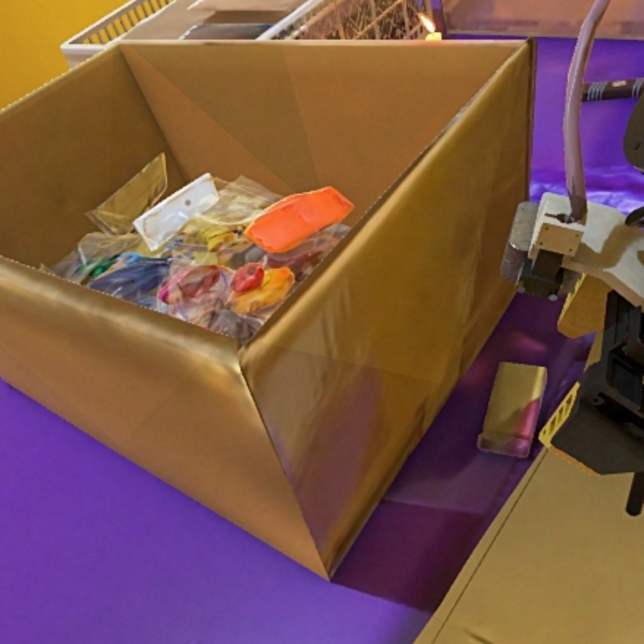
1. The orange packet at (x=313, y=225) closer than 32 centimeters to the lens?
no
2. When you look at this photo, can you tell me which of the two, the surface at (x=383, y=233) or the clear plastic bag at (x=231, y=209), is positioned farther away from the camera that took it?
clear plastic bag at (x=231, y=209)
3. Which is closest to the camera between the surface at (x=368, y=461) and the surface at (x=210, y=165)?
surface at (x=368, y=461)
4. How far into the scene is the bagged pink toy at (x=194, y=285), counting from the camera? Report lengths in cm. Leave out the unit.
45.8
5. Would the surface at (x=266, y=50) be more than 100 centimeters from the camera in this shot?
no
